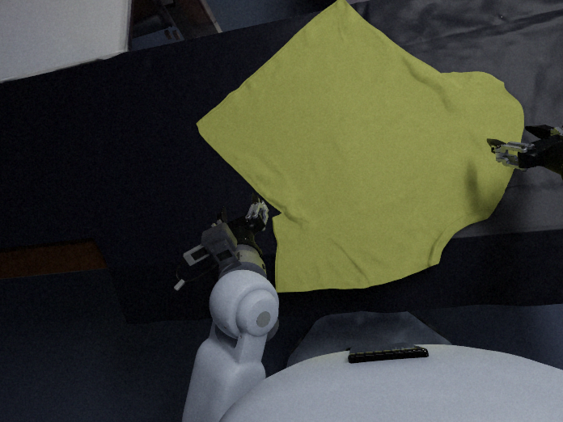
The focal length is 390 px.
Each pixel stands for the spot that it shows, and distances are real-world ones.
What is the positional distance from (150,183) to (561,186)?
2.777 ft

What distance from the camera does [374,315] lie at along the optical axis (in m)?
1.228

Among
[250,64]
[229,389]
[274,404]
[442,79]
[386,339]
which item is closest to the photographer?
[274,404]

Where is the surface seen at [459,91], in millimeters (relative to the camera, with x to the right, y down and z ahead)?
(366, -247, 840)

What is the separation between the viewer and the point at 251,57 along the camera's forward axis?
96.9 centimetres

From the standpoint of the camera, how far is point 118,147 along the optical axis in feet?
3.176

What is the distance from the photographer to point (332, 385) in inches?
11.31

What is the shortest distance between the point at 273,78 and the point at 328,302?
53.4cm

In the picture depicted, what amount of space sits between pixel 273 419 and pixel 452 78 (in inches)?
31.71

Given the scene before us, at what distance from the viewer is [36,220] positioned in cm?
95.2

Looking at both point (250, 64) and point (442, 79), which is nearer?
point (442, 79)

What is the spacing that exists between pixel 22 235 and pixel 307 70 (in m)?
0.817

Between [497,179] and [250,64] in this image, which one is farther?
[250,64]

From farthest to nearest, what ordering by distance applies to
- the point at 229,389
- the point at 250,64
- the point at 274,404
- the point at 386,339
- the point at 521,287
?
the point at 386,339, the point at 250,64, the point at 521,287, the point at 229,389, the point at 274,404

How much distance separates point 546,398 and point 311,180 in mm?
624

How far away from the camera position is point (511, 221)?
75.8 cm

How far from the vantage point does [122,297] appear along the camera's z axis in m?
0.892

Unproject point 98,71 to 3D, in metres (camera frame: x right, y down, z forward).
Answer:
(-0.510, -0.387, 1.052)

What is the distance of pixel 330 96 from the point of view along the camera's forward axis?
0.896m

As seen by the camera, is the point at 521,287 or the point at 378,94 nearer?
the point at 521,287

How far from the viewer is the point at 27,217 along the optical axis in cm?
95.9

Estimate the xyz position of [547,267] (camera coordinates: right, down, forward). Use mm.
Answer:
(485, 103, 758)

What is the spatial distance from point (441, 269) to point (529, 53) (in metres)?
0.485
